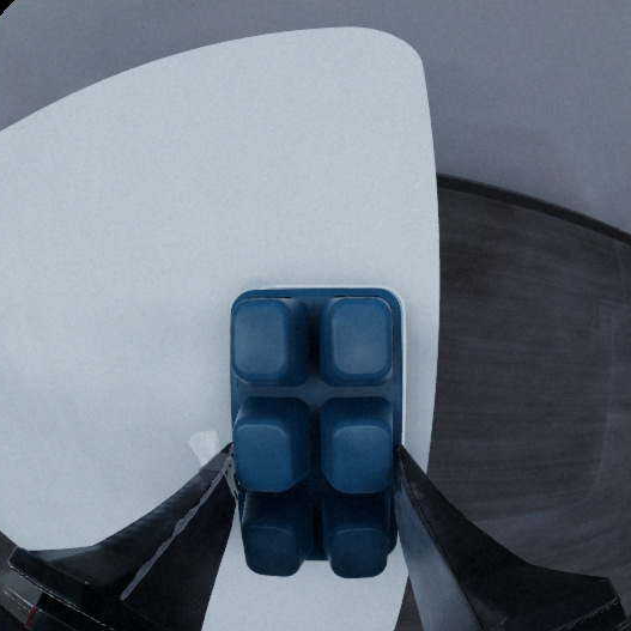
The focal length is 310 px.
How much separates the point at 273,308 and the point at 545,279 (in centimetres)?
95.1

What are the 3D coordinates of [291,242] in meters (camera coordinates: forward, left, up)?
(0.148, 0.012, 0.035)

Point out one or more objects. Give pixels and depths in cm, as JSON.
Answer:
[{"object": "dark blue ice cube tray", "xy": [335, 405], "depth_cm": 10.2}]

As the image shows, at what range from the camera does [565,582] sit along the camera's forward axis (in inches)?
1.09

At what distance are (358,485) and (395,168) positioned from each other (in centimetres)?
14.8

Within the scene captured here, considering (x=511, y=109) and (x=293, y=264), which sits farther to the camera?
(x=511, y=109)

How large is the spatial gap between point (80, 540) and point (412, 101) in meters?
0.362

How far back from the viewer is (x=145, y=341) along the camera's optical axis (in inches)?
5.78

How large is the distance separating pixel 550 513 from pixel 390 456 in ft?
3.485

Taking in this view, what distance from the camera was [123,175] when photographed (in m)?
0.164

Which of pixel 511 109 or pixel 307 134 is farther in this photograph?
pixel 511 109

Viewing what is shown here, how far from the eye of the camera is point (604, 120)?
354mm

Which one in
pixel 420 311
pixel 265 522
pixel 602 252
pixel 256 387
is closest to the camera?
pixel 265 522

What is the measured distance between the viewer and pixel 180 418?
0.140 m

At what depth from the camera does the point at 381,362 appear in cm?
8.9

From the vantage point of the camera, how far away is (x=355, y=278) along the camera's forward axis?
0.143 m

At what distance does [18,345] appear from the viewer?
0.510 ft

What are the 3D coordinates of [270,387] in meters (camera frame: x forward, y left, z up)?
(0.112, 0.017, -0.026)
